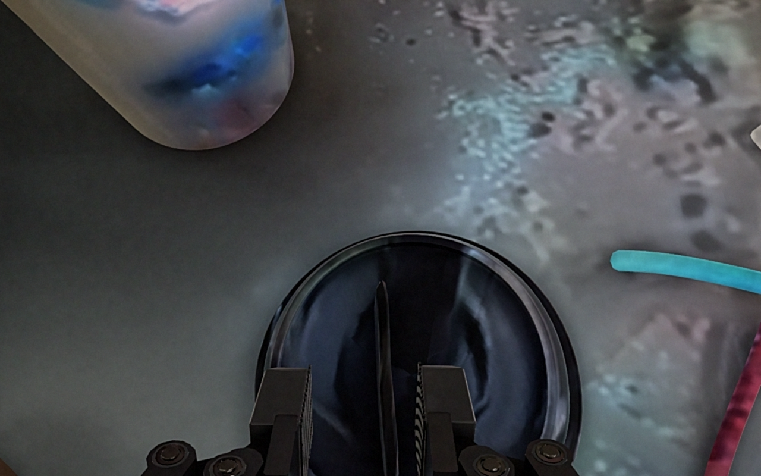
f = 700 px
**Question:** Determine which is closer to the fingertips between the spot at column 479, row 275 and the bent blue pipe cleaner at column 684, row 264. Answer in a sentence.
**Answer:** In the comparison of the spot at column 479, row 275 and the bent blue pipe cleaner at column 684, row 264, the gripper's nearest is the spot at column 479, row 275.

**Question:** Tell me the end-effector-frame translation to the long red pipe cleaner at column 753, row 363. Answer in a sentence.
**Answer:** The TCP reaches the long red pipe cleaner at column 753, row 363 after a tool-frame translation of 10.1 cm right, 2.0 cm down and 3.8 cm forward.

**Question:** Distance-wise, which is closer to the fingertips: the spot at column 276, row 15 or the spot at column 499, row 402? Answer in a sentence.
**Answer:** Between the spot at column 276, row 15 and the spot at column 499, row 402, the end effector is closest to the spot at column 499, row 402.

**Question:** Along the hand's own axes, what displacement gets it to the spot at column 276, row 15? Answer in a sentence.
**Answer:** Measured from the fingertips in the end effector's frame, the spot at column 276, row 15 lies 2.6 cm left, 6.1 cm up and 8.8 cm forward.

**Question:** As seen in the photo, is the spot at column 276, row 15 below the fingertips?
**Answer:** No.

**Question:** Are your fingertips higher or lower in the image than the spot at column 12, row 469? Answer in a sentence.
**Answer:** In the image, the fingertips appear higher than the spot at column 12, row 469.

